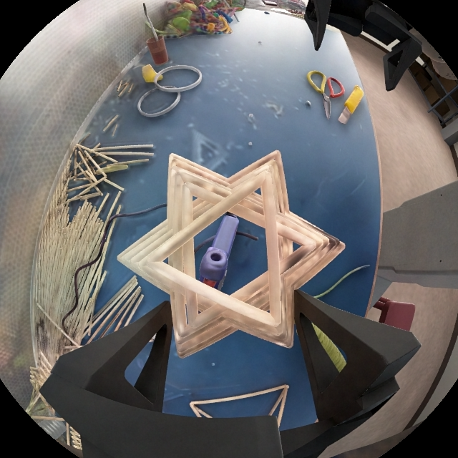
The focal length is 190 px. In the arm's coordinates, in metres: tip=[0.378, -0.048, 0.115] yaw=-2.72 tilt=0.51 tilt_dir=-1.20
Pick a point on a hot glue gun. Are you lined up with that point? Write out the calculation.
Hot glue gun: pixel (217, 270)
Spot straight below the gripper: (228, 280)
Error right in the picture ≈ -0.008 m
Error up in the picture ≈ 0.020 m
Picture right, in the arm's axes = (cos(yaw), sin(yaw)) = (cos(-2.72), sin(-2.72)) = (-0.912, -0.409)
Picture up, in the arm's axes = (-sin(yaw), cos(yaw)) = (0.409, -0.912)
Move = error right × picture right + error up × picture up = -0.008 × (-0.912, -0.409) + 0.020 × (0.409, -0.912) = (0.015, -0.015) m
New position = tip + move = (0.378, -0.048) + (0.015, -0.015) = (0.393, -0.063) m
Length of the move = √(0.015² + (-0.015)²) = 0.021 m
Lined up (within 0.02 m)? 0.021 ≥ 0.02, so no
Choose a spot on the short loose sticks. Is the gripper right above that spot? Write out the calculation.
Short loose sticks: pixel (94, 186)
Spot straight below the gripper: (228, 280)
Error right in the picture ≈ -0.211 m
Error up in the picture ≈ 0.147 m
Picture right, in the arm's axes = (cos(yaw), sin(yaw)) = (cos(-2.72), sin(-2.72)) = (-0.912, -0.409)
Picture up, in the arm's axes = (-sin(yaw), cos(yaw)) = (0.409, -0.912)
Move = error right × picture right + error up × picture up = -0.211 × (-0.912, -0.409) + 0.147 × (0.409, -0.912) = (0.253, -0.048) m
New position = tip + move = (0.378, -0.048) + (0.253, -0.048) = (0.631, -0.096) m
Length of the move = √(0.253² + (-0.048)²) = 0.258 m
Lined up (within 0.02 m)? 0.258 ≥ 0.02, so no
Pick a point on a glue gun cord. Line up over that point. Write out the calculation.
Glue gun cord: pixel (109, 220)
Spot straight below the gripper: (228, 280)
Error right in the picture ≈ -0.166 m
Error up in the picture ≈ 0.085 m
Picture right, in the arm's axes = (cos(yaw), sin(yaw)) = (cos(-2.72), sin(-2.72)) = (-0.912, -0.409)
Picture up, in the arm's axes = (-sin(yaw), cos(yaw)) = (0.409, -0.912)
Move = error right × picture right + error up × picture up = -0.166 × (-0.912, -0.409) + 0.085 × (0.409, -0.912) = (0.186, -0.010) m
New position = tip + move = (0.378, -0.048) + (0.186, -0.010) = (0.564, -0.058) m
Length of the move = √(0.186² + (-0.010)²) = 0.186 m
Already lined up (within 0.02 m)? 0.186 ≥ 0.02, so no
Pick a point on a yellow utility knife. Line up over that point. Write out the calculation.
Yellow utility knife: pixel (343, 118)
Spot straight below the gripper: (228, 280)
Error right in the picture ≈ 0.237 m
Error up in the picture ≈ 0.269 m
Picture right, in the arm's axes = (cos(yaw), sin(yaw)) = (cos(-2.72), sin(-2.72)) = (-0.912, -0.409)
Picture up, in the arm's axes = (-sin(yaw), cos(yaw)) = (0.409, -0.912)
Move = error right × picture right + error up × picture up = 0.237 × (-0.912, -0.409) + 0.269 × (0.409, -0.912) = (-0.106, -0.342) m
New position = tip + move = (0.378, -0.048) + (-0.106, -0.342) = (0.272, -0.390) m
Length of the move = √((-0.106)² + (-0.342)²) = 0.358 m
Already lined up (within 0.02 m)? 0.358 ≥ 0.02, so no
